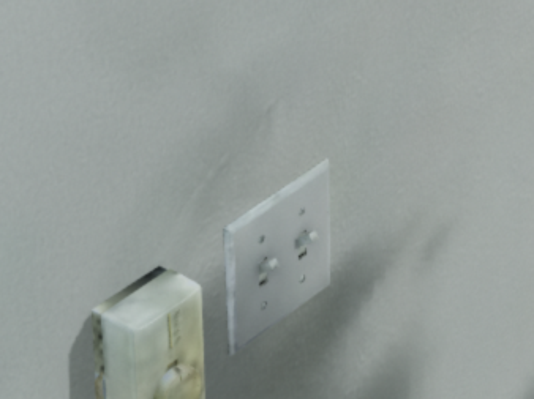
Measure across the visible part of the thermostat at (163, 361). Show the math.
Actual size ≈ 8.0 cm
Edges: (94, 364), (203, 360)
Size in pixels = √((203 - 94)² + (364 - 360)²) = 109 px
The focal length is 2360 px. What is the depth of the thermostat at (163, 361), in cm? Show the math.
Distance from the camera = focal length × actual size / size in pixels = 2360 × 8.0 / 109 = 173.2 cm
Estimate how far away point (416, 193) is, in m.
1.871
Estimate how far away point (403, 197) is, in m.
1.859
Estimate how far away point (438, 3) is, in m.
1.797
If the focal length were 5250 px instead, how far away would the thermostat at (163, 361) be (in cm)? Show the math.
Distance from the camera = focal length × actual size / size in pixels = 5250 × 8.0 / 109 = 385.3 cm
